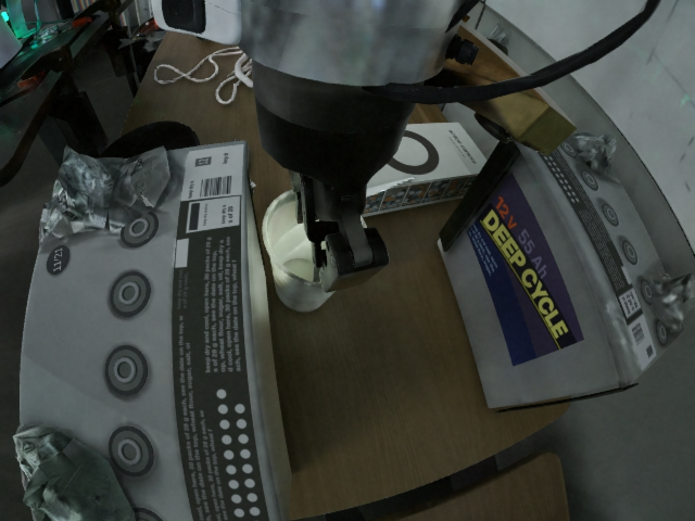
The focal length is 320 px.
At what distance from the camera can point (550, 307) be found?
0.221m

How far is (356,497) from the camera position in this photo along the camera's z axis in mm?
261

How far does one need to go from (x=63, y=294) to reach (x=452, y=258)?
0.377m

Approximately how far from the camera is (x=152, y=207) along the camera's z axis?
0.146m

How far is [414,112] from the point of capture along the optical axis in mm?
544

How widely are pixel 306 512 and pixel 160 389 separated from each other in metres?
0.245

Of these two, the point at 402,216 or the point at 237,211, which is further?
the point at 402,216

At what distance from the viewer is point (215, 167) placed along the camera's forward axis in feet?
0.542

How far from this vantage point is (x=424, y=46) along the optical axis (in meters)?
0.081

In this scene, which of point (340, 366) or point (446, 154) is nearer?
point (340, 366)

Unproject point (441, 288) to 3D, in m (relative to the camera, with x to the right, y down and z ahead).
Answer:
(0.117, 0.034, 0.383)

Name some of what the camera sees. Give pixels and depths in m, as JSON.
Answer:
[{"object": "grey battery", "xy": [527, 232], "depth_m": 0.240}]

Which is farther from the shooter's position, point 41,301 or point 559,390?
point 559,390

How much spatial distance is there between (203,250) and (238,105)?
0.461 meters

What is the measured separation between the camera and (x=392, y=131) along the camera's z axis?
12.5 cm

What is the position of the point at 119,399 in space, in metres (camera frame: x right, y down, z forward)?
(-0.099, 0.061, 0.104)

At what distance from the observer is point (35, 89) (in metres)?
0.241

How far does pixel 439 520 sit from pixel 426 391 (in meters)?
0.153
